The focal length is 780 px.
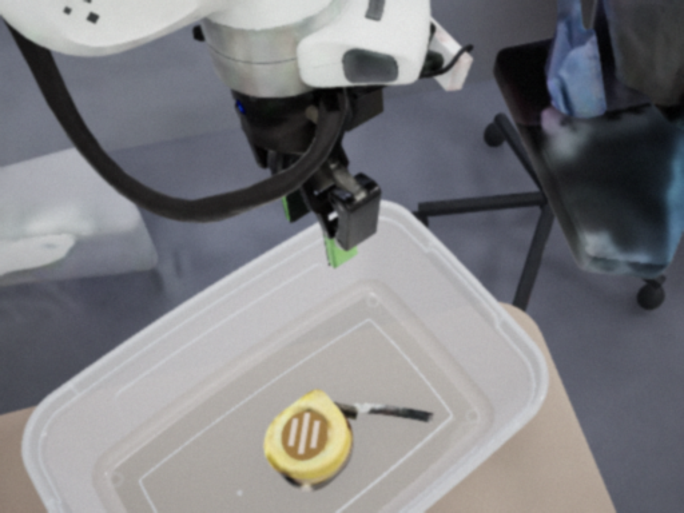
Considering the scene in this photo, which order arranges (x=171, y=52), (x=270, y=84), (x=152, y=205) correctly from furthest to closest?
(x=171, y=52) → (x=152, y=205) → (x=270, y=84)

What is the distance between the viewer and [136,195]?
0.490 meters

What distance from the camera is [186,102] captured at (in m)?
1.949

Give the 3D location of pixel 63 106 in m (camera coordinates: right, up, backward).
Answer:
(-0.180, 0.097, -0.503)

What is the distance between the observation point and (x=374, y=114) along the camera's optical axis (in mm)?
520

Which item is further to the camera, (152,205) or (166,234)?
(166,234)

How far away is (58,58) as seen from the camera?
6.626 feet

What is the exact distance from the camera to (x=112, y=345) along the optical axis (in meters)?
1.629

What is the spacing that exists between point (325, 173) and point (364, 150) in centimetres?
139.0

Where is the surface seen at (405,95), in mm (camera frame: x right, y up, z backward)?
(159, 404, -1960)

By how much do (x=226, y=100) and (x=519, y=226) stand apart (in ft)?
2.567

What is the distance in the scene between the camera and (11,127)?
1908mm

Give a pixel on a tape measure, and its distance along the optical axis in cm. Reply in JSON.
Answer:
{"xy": [323, 429], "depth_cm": 58.2}

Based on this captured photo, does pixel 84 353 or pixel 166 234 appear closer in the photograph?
pixel 84 353

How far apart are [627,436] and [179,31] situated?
147.2 cm

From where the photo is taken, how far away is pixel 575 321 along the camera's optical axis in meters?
1.658

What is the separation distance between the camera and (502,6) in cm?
211.5

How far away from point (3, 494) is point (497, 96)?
5.286 feet
